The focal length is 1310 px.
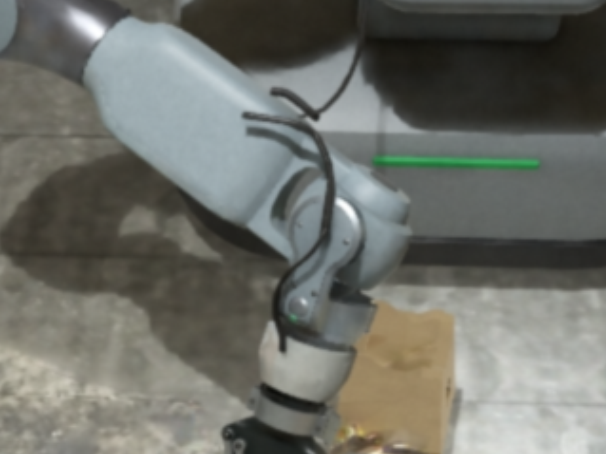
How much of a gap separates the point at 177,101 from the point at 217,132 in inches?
1.59

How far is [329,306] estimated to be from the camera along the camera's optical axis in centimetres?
101.0

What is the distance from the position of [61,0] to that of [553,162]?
1.693ft

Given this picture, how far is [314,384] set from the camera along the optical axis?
1026mm

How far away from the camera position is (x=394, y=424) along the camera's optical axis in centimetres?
126.7

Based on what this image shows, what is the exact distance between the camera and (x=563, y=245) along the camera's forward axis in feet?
4.575

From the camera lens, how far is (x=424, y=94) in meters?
1.290

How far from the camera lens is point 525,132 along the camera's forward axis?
128.5 cm

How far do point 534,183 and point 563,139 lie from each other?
0.185 ft

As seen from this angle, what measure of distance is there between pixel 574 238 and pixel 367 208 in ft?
1.480

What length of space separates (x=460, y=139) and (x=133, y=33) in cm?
37.8

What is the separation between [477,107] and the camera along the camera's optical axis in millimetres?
1287

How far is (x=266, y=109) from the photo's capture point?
3.344 feet

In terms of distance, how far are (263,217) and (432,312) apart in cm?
27.3

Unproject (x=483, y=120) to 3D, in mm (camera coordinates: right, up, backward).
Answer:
(171, 100, -1286)

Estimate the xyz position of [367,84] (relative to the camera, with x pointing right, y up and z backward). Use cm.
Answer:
(6.1, 13.7, -129.4)

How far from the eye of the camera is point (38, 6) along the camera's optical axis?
1.037 meters

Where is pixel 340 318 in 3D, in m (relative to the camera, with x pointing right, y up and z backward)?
(0.029, -0.071, -1.017)
